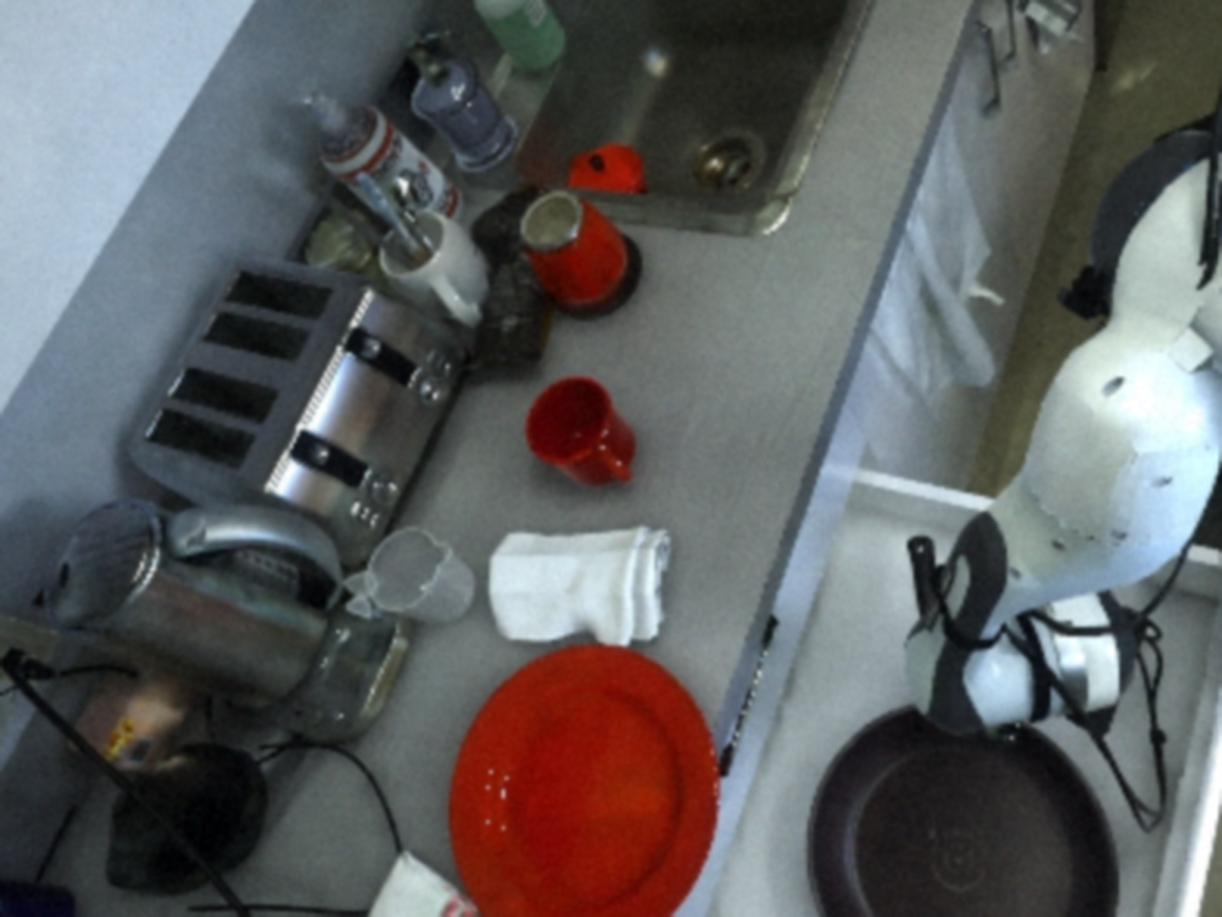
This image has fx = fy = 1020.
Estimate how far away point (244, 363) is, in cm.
104.7
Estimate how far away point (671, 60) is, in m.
1.504
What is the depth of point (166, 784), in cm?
105.3
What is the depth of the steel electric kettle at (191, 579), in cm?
94.9
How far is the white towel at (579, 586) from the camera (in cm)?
97.7
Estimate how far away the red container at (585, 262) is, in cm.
109.6
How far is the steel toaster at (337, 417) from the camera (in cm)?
107.4
